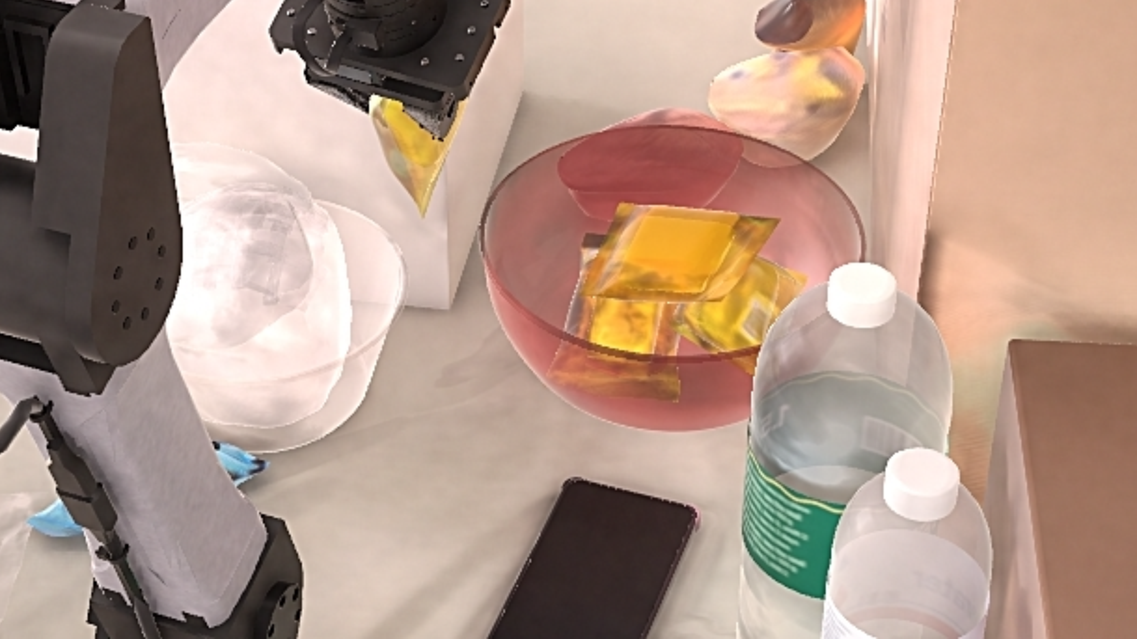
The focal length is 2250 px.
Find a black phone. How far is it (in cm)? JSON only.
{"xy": [575, 580], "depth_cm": 117.3}
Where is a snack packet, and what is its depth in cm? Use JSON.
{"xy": [802, 110], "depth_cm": 146.7}
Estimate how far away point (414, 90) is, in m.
1.070
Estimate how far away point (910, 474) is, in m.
0.918
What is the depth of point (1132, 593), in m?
0.921
